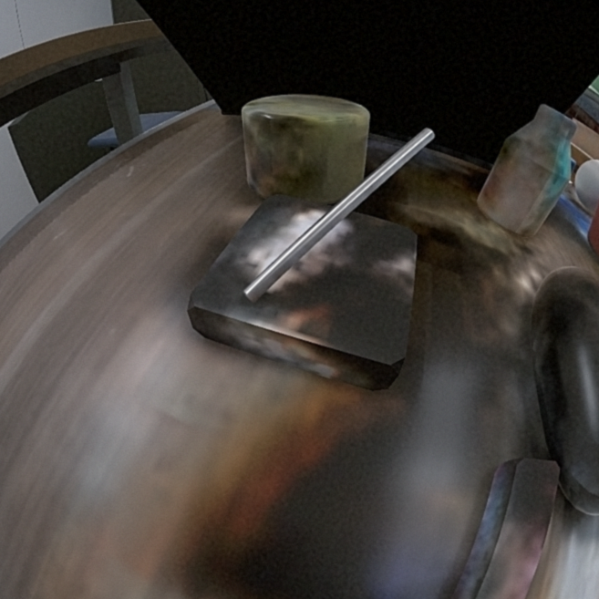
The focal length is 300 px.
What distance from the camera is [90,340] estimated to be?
9.9cm

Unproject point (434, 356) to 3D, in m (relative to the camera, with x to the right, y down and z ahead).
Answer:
(0.051, 0.021, 0.105)

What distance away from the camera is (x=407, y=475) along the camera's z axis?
76 millimetres

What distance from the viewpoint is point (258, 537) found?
63 millimetres

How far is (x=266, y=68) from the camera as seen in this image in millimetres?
194

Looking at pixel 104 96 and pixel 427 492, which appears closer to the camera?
pixel 427 492

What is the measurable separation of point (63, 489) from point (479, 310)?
0.178 metres

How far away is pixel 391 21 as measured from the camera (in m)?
0.117

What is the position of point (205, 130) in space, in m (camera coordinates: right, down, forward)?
(-0.090, -0.166, 0.253)

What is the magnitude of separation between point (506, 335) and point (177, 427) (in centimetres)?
13.7

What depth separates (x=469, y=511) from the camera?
0.067 m

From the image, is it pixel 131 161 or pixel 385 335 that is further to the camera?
pixel 131 161

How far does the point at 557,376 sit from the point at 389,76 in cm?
21.0

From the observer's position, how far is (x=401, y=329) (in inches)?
3.50

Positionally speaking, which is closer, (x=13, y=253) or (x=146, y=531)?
(x=146, y=531)

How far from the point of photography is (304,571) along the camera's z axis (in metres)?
0.057

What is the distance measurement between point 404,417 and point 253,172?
5.55 inches

